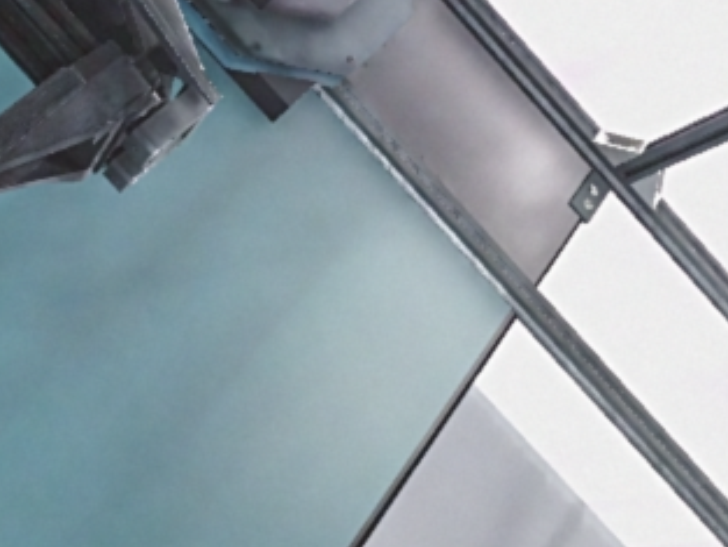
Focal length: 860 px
Not the pixel distance, the real one: how far is the point at (x=377, y=115) from the point at (x=70, y=5)? (in centimeters) Roughly is fine. roughly 36 cm
How far does the point at (x=156, y=15) lie from the point of view of this shot? (in centimeters) Roughly is fine. roughly 28 cm
In the actual world, the point at (x=447, y=45) is how far from the point at (x=73, y=133)? (in centimeters) Roughly is fine. roughly 51 cm
the point at (x=38, y=422) further from lens than the point at (x=70, y=5)
Reply YES or NO. YES
Along the viewing direction, how far away is the point at (x=73, y=133)? (in centimeters) Roughly is fine. roughly 27 cm
Tell me if the point at (x=377, y=115) is nearer to the camera than 150 cm. Reply YES or NO. YES
